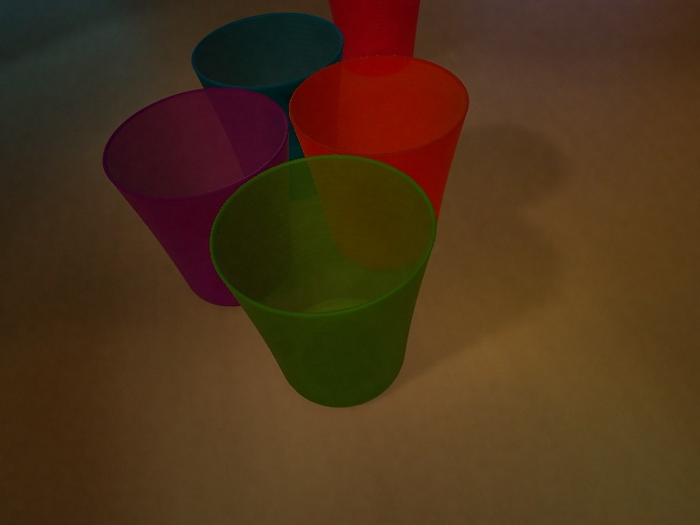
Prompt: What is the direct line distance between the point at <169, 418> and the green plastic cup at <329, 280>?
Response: 8.9 centimetres

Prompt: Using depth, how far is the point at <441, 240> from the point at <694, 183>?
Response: 14.3 centimetres

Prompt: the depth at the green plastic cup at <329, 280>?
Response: 24.4 centimetres

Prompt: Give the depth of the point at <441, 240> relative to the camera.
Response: 28.0 centimetres

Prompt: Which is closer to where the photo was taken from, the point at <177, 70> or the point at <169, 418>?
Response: The point at <169, 418>

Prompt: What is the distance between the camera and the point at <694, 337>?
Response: 23.1 centimetres

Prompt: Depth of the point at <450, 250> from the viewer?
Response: 27.5 centimetres

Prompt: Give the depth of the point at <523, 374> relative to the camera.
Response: 22.6 centimetres

